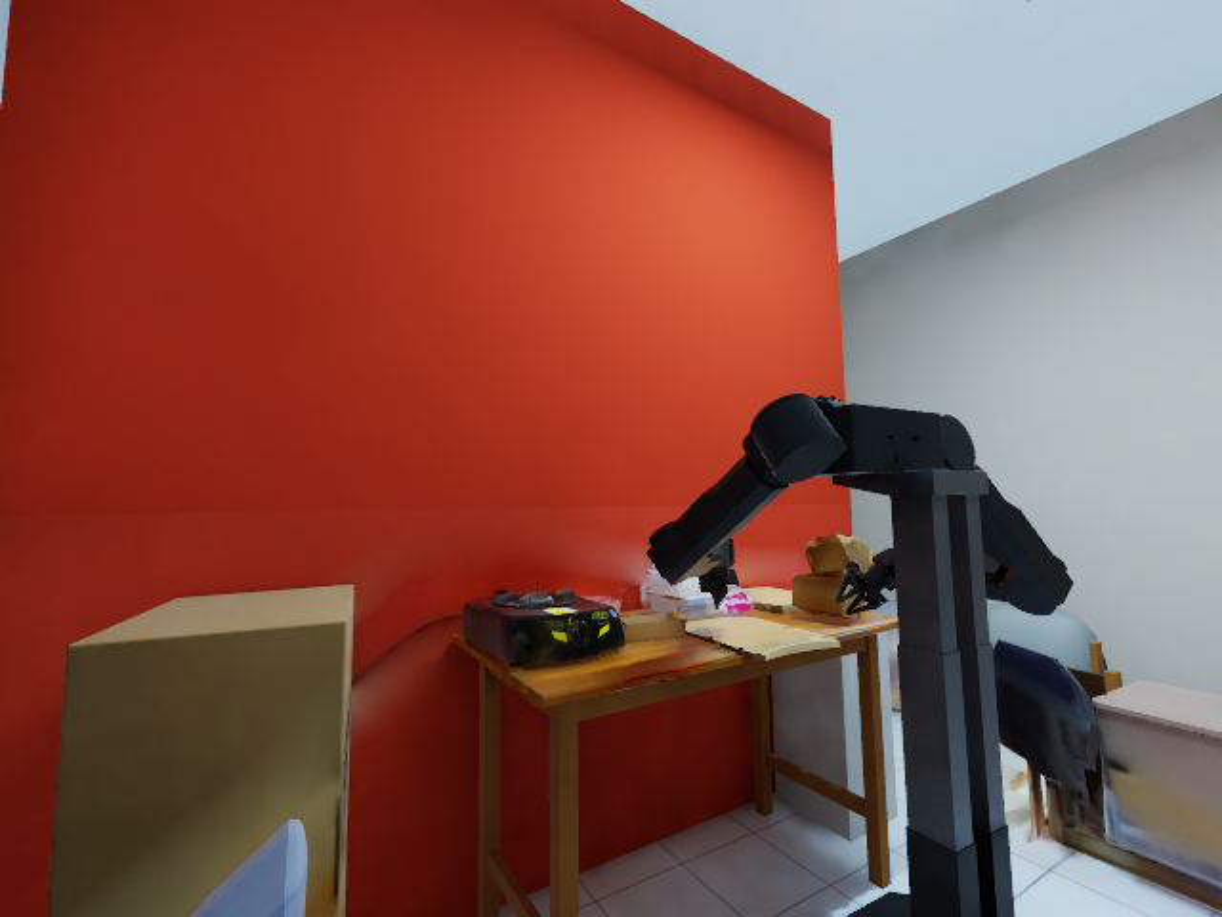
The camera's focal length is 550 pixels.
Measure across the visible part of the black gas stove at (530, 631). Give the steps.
True size ≈ 42.9 cm
Endpoints: (462, 631), (624, 631)
Size in pixels = 624 − 462 = 162 px
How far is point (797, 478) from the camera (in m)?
0.941
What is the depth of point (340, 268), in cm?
146.5
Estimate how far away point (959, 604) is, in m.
0.908
